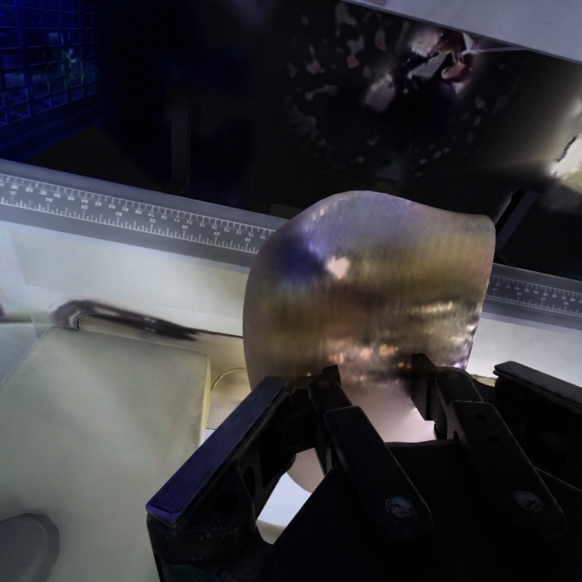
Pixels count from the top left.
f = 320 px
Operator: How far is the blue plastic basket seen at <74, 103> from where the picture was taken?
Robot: 49.7cm.
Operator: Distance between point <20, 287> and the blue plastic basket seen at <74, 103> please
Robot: The distance is about 36.7cm.
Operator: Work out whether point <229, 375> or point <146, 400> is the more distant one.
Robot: Point <229, 375>, by depth.
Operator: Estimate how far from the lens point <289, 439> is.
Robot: 11.3cm.
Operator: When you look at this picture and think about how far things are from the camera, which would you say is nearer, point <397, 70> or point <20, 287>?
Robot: point <20, 287>
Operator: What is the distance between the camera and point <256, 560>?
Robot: It's roughly 6.8cm from the lens.
